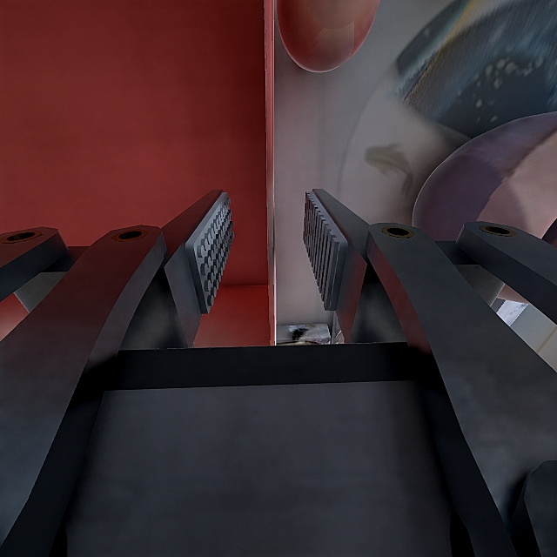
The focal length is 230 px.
Along the optical axis, the surface at (x=473, y=219) is offset behind the surface at (x=328, y=204) by 2.0 inches.
Relative to the camera, the surface at (x=549, y=233) sits at a depth of 6.8 inches.
The camera's distance to the surface at (x=94, y=31) comes out to 5.3 inches.
Depth comparison of the surface at (x=530, y=518) and the surface at (x=219, y=147): the farther is the surface at (x=219, y=147).
The camera's distance to the surface at (x=479, y=314) comes out to 1.0 inches.
The distance from the surface at (x=94, y=31) to the surface at (x=479, y=314) is 8.8 inches.
